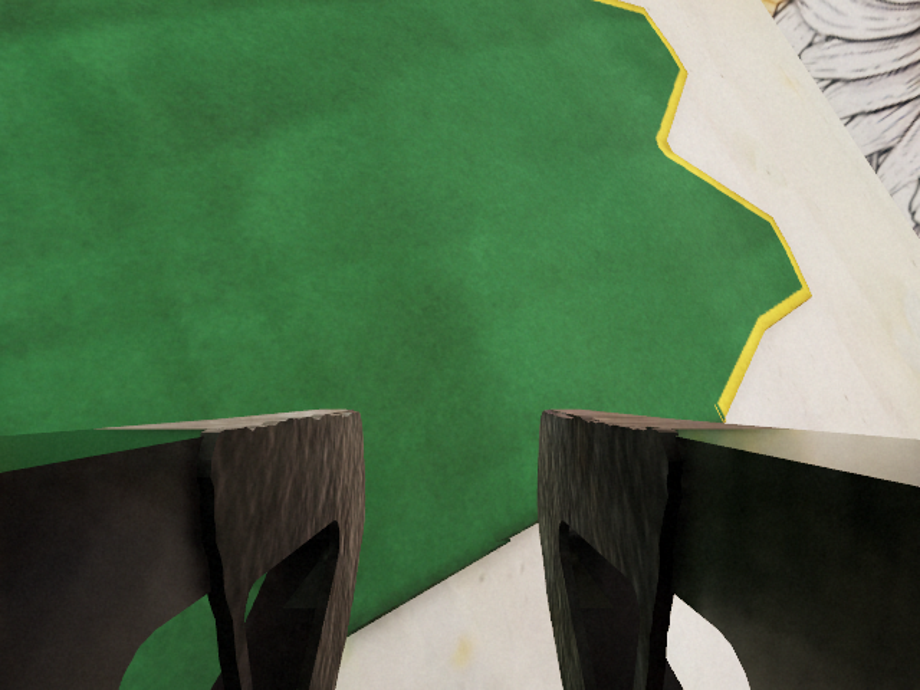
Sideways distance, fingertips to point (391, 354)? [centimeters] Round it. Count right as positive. -2
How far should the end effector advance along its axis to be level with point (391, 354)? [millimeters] 119
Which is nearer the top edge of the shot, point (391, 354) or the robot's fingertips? point (391, 354)
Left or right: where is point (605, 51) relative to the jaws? right
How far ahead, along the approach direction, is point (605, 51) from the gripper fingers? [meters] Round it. 0.32
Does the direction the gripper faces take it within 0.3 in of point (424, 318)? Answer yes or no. no
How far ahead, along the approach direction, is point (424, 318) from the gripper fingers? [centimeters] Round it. 14
